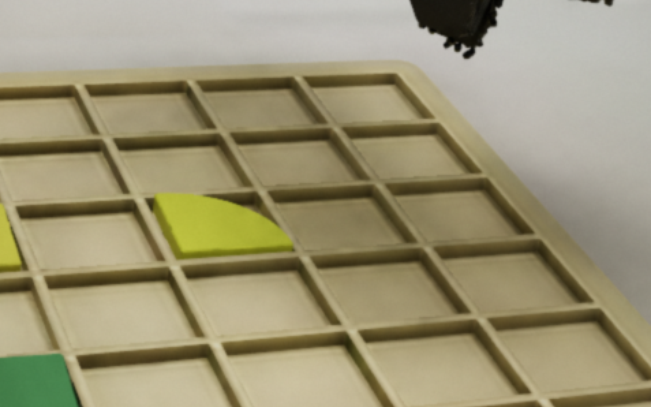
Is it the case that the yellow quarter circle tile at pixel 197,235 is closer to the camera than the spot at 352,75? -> Yes.
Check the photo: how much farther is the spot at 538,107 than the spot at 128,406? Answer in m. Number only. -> 0.147
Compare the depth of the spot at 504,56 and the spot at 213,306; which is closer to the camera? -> spot at 213,306
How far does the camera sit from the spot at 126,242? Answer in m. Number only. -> 0.392
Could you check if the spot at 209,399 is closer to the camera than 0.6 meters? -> Yes.
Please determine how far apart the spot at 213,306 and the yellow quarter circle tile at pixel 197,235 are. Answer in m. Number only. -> 0.022
